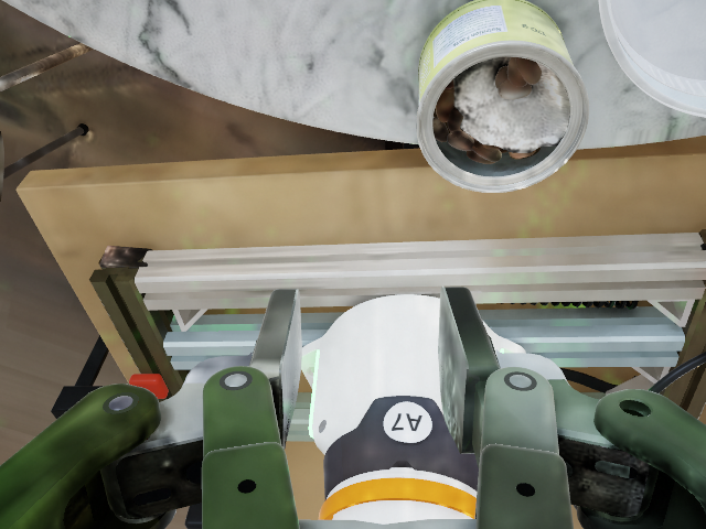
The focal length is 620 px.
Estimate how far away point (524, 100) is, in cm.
32.9
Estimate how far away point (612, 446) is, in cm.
10.3
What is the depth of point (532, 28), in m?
0.307
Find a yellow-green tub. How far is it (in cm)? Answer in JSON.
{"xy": [468, 35], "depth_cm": 30.9}
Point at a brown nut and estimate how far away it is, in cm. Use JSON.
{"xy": [464, 140], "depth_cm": 34.6}
